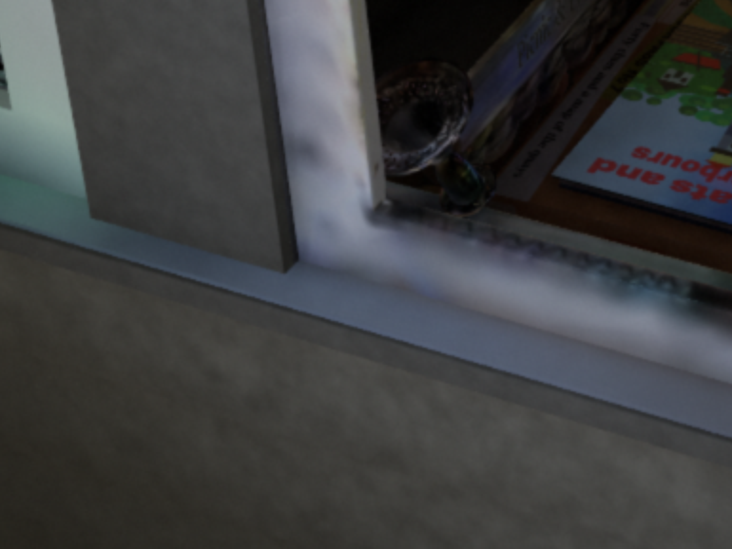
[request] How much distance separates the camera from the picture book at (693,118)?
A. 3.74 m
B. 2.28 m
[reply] B. 2.28 m
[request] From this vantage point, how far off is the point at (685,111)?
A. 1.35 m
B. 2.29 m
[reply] B. 2.29 m
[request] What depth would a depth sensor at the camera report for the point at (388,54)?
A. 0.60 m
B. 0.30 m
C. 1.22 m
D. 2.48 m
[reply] D. 2.48 m
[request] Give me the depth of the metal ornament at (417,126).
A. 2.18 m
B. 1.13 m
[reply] A. 2.18 m
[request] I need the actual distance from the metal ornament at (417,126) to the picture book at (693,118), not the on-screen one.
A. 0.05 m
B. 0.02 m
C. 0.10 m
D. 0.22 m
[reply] D. 0.22 m
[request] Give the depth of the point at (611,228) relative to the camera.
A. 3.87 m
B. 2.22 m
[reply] B. 2.22 m
